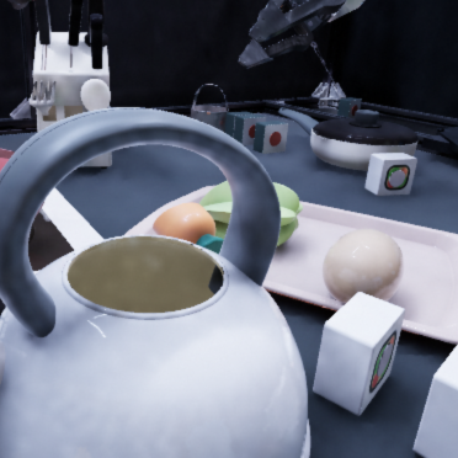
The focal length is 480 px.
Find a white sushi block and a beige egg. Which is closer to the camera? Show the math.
White sushi block: at (376, 328), depth ≈ 19.3 cm
Beige egg: at (367, 254), depth ≈ 24.7 cm
Compare the depths: 19.3 < 24.7
Closer: white sushi block
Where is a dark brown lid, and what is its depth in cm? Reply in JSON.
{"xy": [401, 134], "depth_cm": 51.3}
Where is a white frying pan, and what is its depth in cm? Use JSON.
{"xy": [356, 159], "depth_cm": 51.4}
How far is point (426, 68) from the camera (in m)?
0.831
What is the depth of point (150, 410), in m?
0.124
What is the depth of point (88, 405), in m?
0.125
